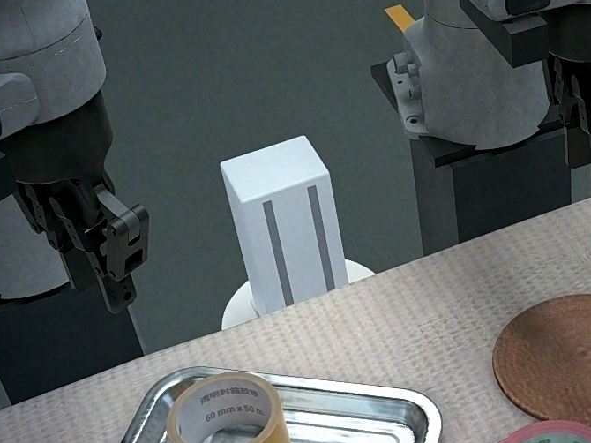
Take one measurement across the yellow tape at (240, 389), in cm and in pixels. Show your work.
Physical size ~ 9.4 cm
Edges: (167, 415), (283, 415)
Size in the image = 283 - 167 = 116 px
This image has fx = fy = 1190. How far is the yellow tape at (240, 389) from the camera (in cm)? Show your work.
Distance = focal length * physical size / size in the image = 1190 * 9.4 / 116 = 96.4 cm
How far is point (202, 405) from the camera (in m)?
0.97
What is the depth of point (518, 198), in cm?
131.7
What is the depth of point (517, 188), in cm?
130.8
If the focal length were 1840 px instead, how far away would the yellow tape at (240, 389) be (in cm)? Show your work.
Distance = focal length * physical size / size in the image = 1840 * 9.4 / 116 = 149.1 cm
